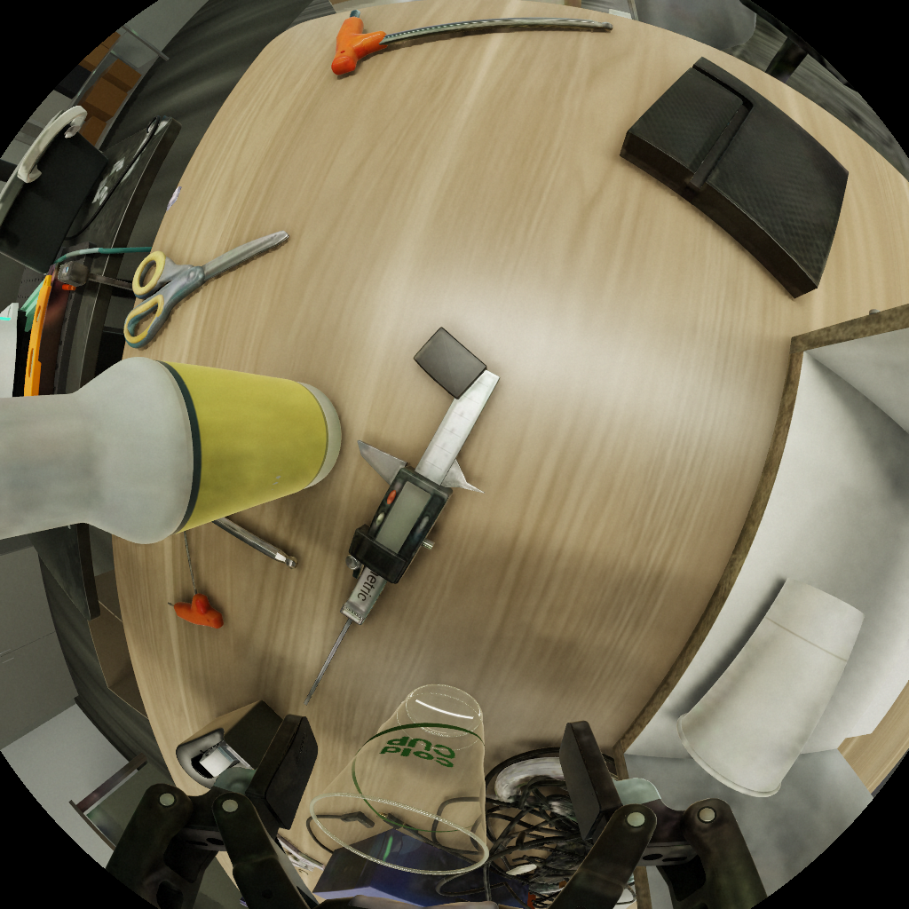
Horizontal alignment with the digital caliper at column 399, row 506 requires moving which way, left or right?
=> Left.
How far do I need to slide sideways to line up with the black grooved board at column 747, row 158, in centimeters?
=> 19.1 cm to the right.
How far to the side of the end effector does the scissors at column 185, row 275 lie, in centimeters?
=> 20.7 cm to the left.
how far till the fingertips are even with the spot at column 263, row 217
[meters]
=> 0.139 m.
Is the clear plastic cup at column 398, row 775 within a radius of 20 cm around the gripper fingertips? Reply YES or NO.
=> YES.
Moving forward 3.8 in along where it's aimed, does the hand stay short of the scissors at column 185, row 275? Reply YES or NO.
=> YES.
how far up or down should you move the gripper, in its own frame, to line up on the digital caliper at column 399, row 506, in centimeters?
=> 5.3 cm up.
